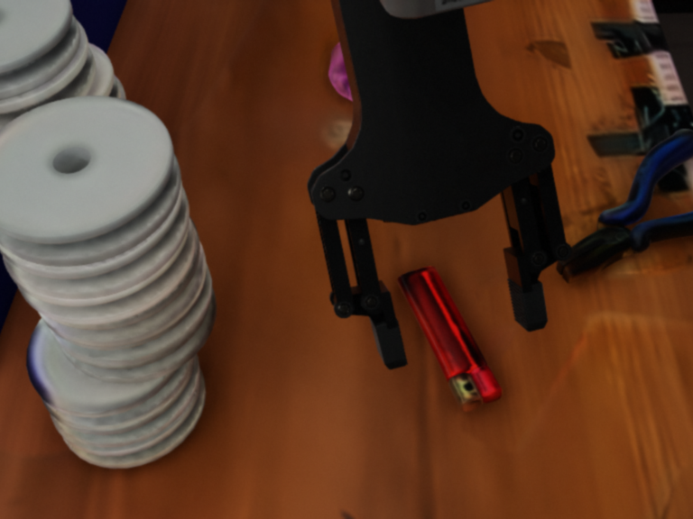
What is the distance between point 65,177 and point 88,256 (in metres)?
0.029

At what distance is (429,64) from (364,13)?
29mm

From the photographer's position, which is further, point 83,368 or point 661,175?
point 661,175

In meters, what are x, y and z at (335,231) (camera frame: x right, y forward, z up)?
(-0.004, 0.317, 0.010)

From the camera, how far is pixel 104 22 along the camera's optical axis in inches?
22.96

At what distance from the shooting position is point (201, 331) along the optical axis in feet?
1.238

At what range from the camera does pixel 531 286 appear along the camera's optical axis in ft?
1.088

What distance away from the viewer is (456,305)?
0.434 metres

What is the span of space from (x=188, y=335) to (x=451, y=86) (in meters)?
0.145

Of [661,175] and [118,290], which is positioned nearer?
[118,290]

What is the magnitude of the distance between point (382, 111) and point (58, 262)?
121 mm

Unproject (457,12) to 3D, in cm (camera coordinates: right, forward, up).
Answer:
(3.9, 30.3, 8.6)

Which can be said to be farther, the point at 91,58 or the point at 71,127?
the point at 91,58

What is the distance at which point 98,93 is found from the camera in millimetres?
378

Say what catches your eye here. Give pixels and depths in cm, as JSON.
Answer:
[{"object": "blue handled pliers", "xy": [586, 253], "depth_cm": 44.7}, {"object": "red lighter", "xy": [469, 377], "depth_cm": 40.5}]

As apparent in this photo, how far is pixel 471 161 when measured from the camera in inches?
12.39

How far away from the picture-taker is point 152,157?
306mm

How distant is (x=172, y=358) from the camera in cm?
37.0
